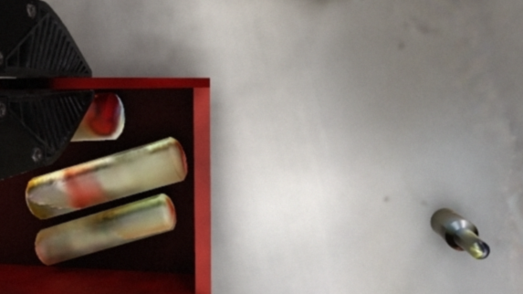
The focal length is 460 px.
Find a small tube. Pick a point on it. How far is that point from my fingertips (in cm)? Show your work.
Where the fingertips would meet: at (62, 83), depth ≈ 19.7 cm
Small tube: at (161, 214), depth ≈ 21.1 cm
Forward = object depth − fingertip depth = 21.1 − 19.7 = 1.4 cm
Right of the fingertips ≈ 4.0 cm
Down from the fingertips ≈ 5.8 cm
Distance = √(forward² + right² + down²) = √(1.4² + 4.0² + 5.8²) = 7.2 cm
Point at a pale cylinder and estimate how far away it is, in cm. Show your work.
Pixel: (145, 174)
Opposite edges: (27, 202), (185, 156)
Size in pixels = √((185 − 27)² + (202 − 156)²) = 165 px
Actual size ≈ 7.7 cm
Depth = focal length × actual size ÷ size in pixels = 460 × 7.7 ÷ 165 = 21.5 cm
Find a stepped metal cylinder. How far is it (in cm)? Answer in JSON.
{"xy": [447, 228], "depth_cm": 22.0}
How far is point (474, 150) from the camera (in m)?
0.237
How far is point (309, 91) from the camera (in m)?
0.245
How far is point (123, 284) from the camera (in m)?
0.219
